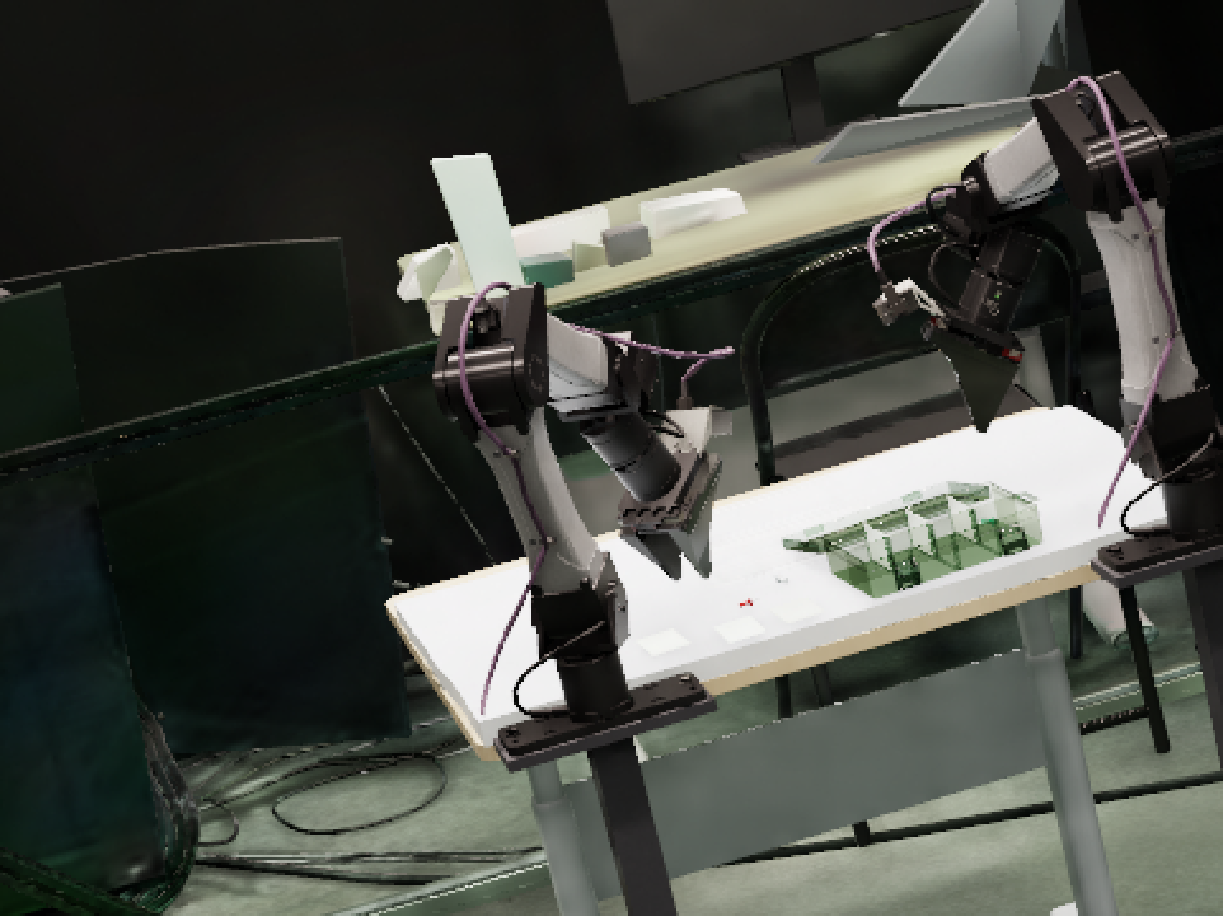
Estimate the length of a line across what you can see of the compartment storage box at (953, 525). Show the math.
Real size: about 22.4 cm
Opposite edges: (829, 566), (1037, 498)
Size in the image = sqrt((1037 - 829)^2 + (566 - 498)^2) = 219 px
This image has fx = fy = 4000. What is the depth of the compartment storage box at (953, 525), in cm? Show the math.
Depth = focal length * real size / size in the image = 4000 * 22.4 / 219 = 409.1 cm
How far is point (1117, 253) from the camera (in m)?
3.836
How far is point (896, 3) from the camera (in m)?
5.811
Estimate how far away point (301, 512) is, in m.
5.806
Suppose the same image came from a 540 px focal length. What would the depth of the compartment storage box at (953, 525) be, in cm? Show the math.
Depth = focal length * real size / size in the image = 540 * 22.4 / 219 = 55.2 cm
